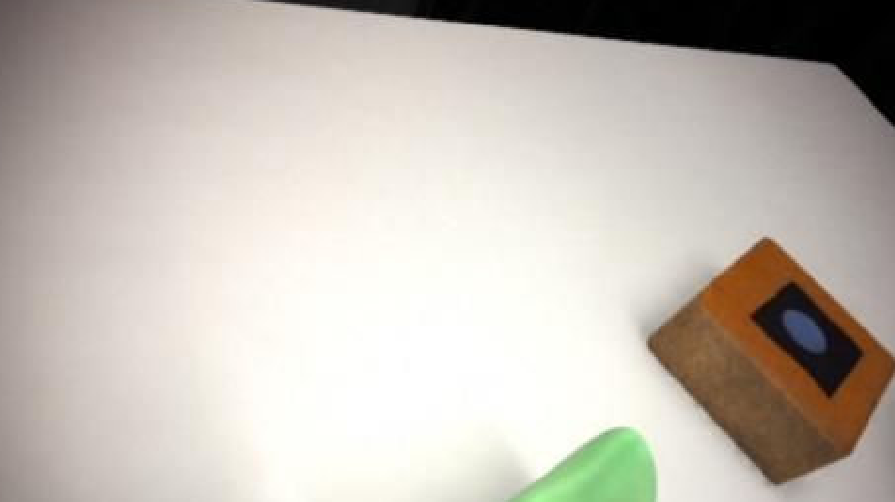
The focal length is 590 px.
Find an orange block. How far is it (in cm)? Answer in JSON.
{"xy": [754, 318], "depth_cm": 26.2}
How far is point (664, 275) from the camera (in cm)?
32.0
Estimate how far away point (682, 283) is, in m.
0.322
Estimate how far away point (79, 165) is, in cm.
22.1
